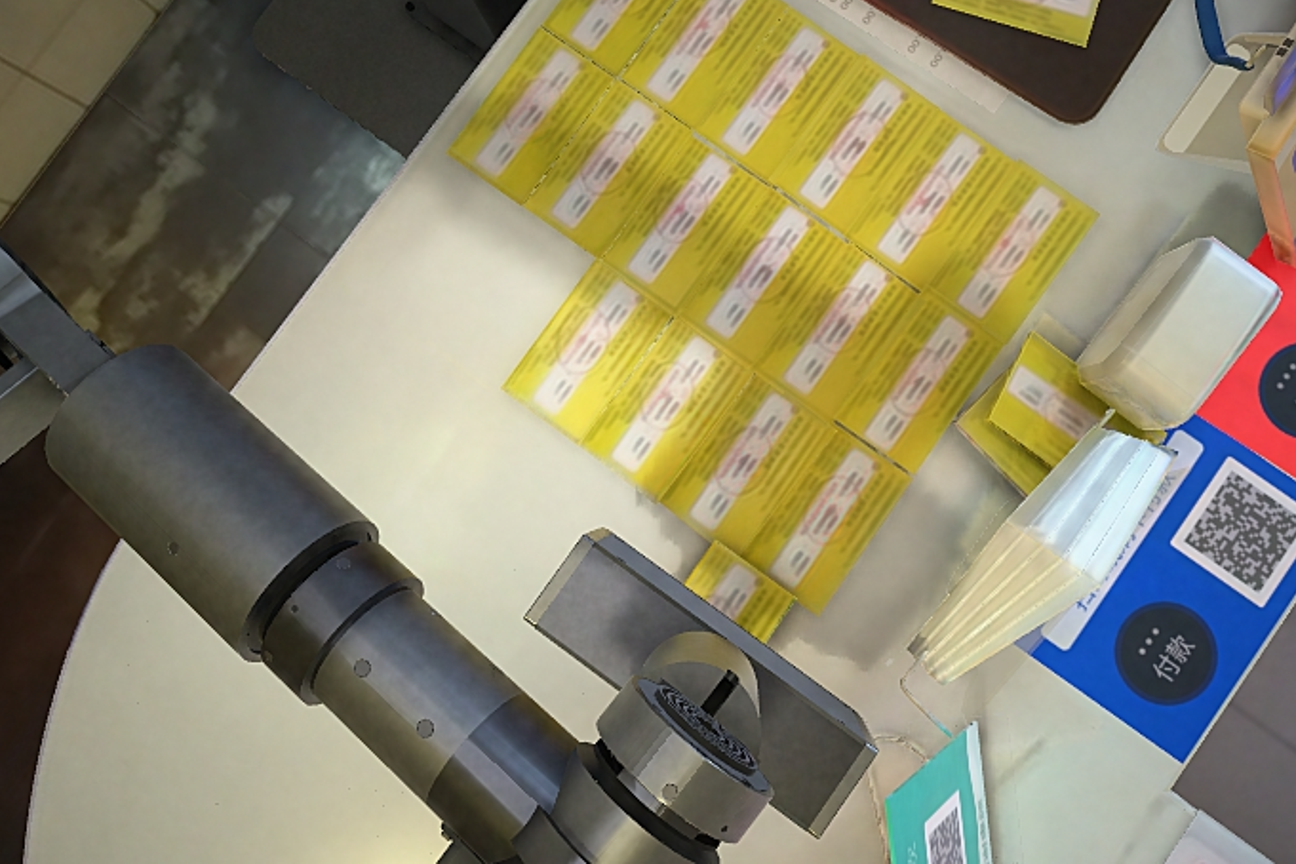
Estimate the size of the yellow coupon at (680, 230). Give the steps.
Actual size ≈ 9.2 cm
Edge pixels: (637, 292), (730, 160)
Size in pixels = √((730 - 637)² + (292 - 160)²) = 161 px
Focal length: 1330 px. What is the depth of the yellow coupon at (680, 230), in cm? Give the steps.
Depth = focal length × actual size / size in pixels = 1330 × 9.2 / 161 = 76.0 cm
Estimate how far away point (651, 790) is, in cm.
38.2
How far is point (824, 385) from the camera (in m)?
0.740
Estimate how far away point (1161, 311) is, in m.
0.651
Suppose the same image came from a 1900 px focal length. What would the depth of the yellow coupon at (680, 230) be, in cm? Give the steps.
Depth = focal length × actual size / size in pixels = 1900 × 9.2 / 161 = 108.6 cm
